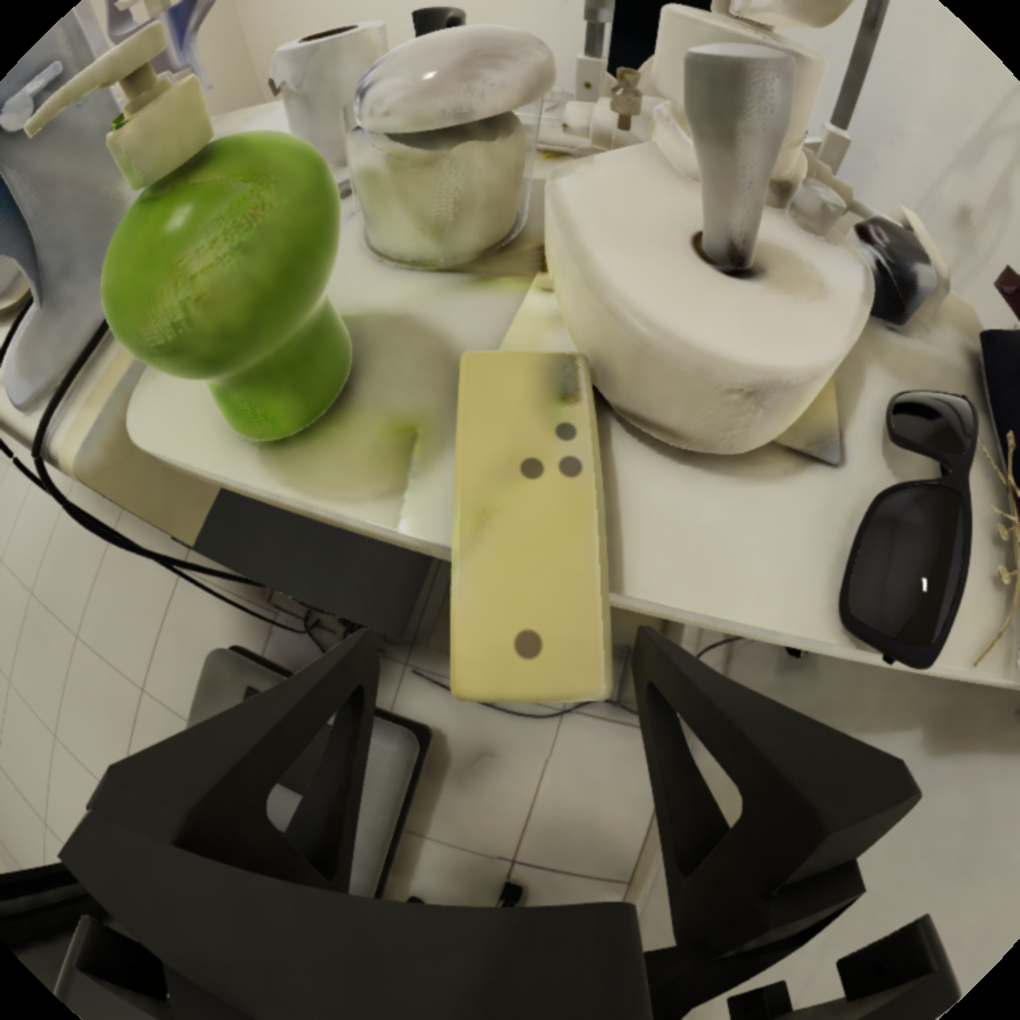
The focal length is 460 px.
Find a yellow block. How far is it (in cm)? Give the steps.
Pixel: (550, 457)
Edge pixels: (453, 526), (605, 526)
Apparent size = 605 - 453 = 152 px
True size ≈ 4.1 cm
Depth = focal length * true size / apparent size = 460 * 4.1 / 152 = 12.4 cm
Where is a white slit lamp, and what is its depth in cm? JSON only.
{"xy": [713, 218], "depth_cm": 11.6}
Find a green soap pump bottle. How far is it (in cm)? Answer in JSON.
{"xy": [187, 298], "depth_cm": 8.2}
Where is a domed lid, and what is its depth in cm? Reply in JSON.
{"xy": [476, 89], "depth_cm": 11.4}
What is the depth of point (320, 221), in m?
0.098
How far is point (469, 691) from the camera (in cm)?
10.6
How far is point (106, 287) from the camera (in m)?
0.078
